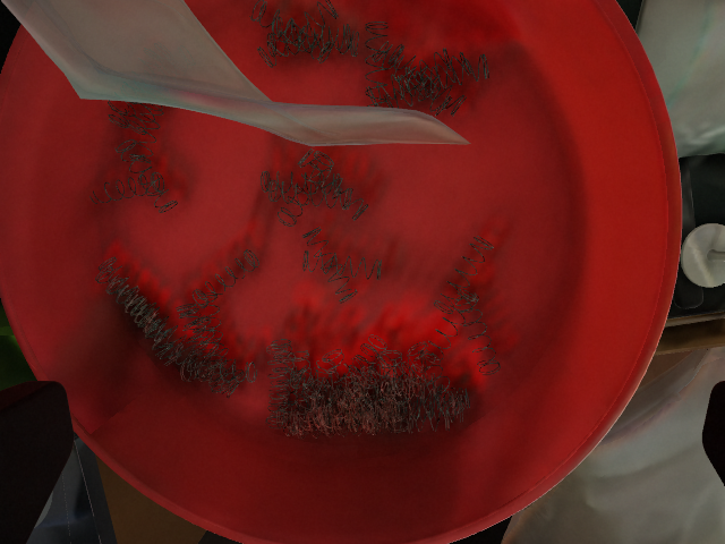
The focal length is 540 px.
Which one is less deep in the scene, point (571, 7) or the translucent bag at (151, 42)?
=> the translucent bag at (151, 42)
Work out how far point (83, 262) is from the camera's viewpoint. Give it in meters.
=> about 0.216 m
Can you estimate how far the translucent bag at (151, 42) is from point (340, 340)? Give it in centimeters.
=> about 13.1 cm
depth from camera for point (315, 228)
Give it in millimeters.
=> about 211 mm
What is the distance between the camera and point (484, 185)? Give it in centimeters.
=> about 19.6 cm
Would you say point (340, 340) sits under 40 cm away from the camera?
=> yes
